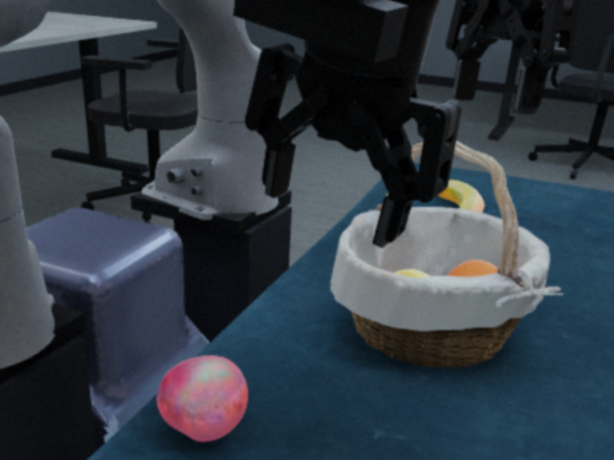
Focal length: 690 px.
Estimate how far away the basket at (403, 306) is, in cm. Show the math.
Physical span ≈ 20.4 cm
Edges: (360, 334), (517, 217)
Span in the image = sqrt((517 - 360)^2 + (334 - 217)^2) = 196 px
Depth = focal length * physical span / span in the image = 690 * 20.4 / 196 = 71.8 cm
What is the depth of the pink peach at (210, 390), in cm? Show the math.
Physical span ≈ 7.6 cm
Edges: (173, 428), (235, 365)
Span in the image = sqrt((235 - 173)^2 + (428 - 365)^2) = 88 px
Depth = focal length * physical span / span in the image = 690 * 7.6 / 88 = 59.6 cm
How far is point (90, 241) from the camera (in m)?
0.907
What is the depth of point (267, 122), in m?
0.483
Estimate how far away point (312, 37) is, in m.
0.357
